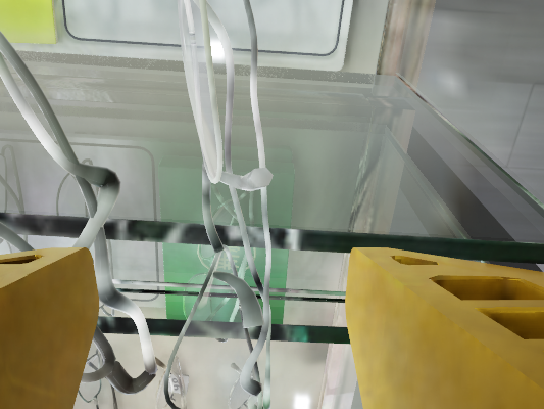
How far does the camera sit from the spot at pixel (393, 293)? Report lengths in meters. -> Its depth is about 0.061 m.
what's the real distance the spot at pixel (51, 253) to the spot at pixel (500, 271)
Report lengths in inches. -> Approximately 2.5 in.
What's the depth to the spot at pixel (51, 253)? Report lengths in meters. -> 0.074 m.
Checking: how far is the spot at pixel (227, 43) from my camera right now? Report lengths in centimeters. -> The depth is 9.5 cm.
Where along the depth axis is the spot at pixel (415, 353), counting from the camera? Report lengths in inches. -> 2.1 in from the camera.
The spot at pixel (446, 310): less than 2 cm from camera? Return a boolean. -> false
